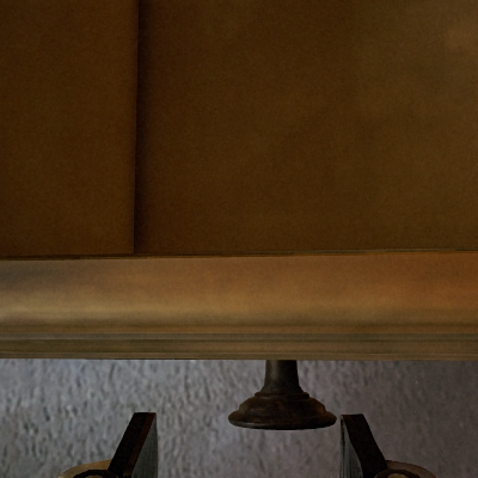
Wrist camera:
how far is the hand from pixel x=375, y=37 at the finger tips
[A] 1.618m [B] 0.750m [C] 0.161m [D] 0.347m
[C]
What's the tool-frame vertical offset between the gripper's line and pixel x=336, y=54?
[A] 0.124m up [B] 0.124m down
[A]
Sideways adjustment for pixel x=336, y=54?
[A] 0.035m left [B] 0.035m right
[B]
What distance separates pixel x=336, y=54 from the camera?
[A] 0.256m [B] 0.122m [C] 0.058m
[A]
